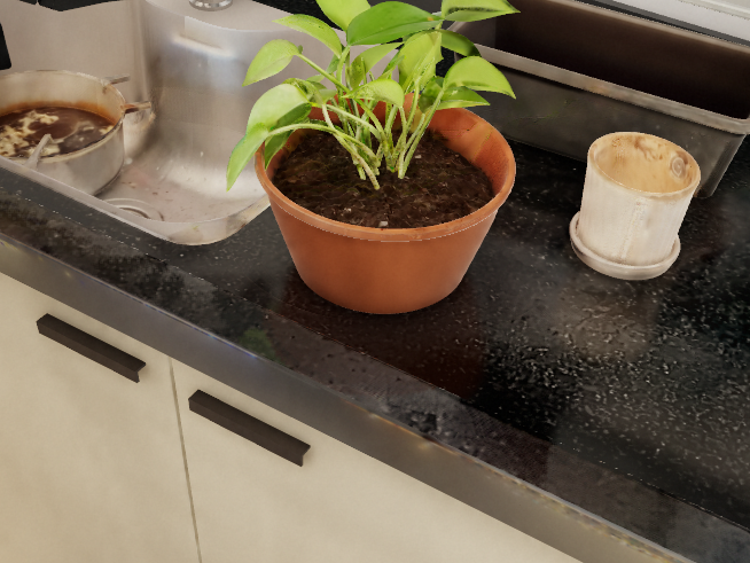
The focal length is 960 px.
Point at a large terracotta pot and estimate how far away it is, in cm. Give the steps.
Position in the image: (388, 181)
Edge pixels: (367, 312), (375, 5)
Span in pixels = √((375 − 367)² + (312 − 5)²) = 307 px
True span ≈ 24.3 cm
Depth = focal length × true span ÷ span in pixels = 960 × 24.3 ÷ 307 = 76.0 cm
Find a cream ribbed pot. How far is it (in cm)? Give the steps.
Position in the image: (640, 221)
Edge pixels: (615, 277), (652, 135)
Span in pixels = √((652 − 615)² + (277 − 135)²) = 147 px
True span ≈ 13.4 cm
Depth = focal length × true span ÷ span in pixels = 960 × 13.4 ÷ 147 = 87.5 cm
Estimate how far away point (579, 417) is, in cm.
74.3
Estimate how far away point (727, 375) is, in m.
0.790
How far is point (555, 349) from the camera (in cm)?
79.7
